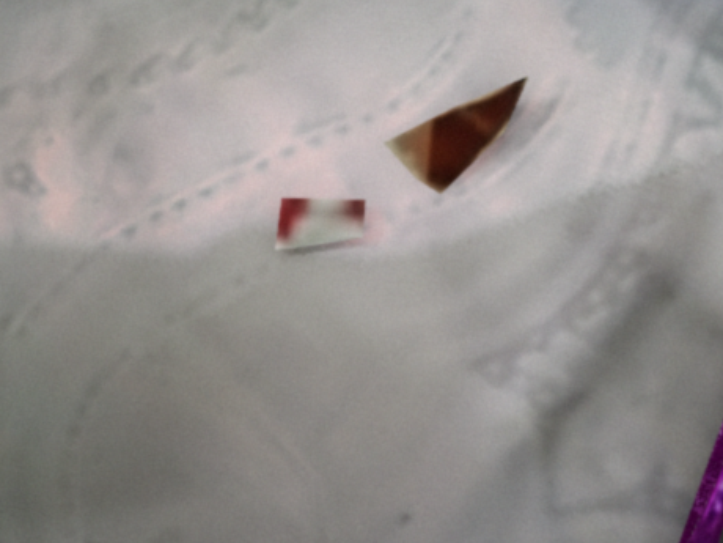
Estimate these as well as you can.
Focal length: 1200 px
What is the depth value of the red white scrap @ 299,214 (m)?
0.248 meters
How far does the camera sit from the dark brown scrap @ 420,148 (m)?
0.252 meters
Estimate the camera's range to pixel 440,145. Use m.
0.251 meters
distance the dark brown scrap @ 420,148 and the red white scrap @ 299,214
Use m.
0.029 meters
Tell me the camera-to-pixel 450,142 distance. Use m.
0.251 meters
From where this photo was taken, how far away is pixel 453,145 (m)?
0.251 meters
